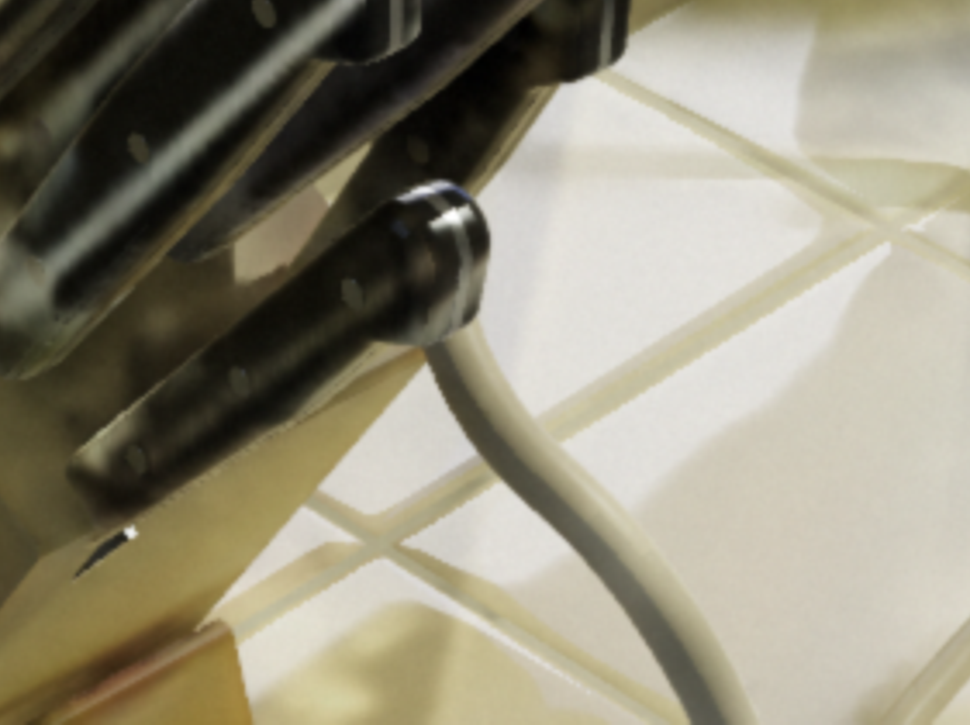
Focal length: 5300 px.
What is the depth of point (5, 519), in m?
0.769
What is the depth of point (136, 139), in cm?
72.8
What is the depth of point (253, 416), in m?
0.733
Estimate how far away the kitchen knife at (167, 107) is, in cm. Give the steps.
Real size: about 2.1 cm
Endpoints: (129, 69), (237, 177)
Size in the image = sqrt((237 - 129)^2 + (177 - 69)^2) = 153 px
Depth = focal length * real size / size in the image = 5300 * 2.1 / 153 = 72.7 cm
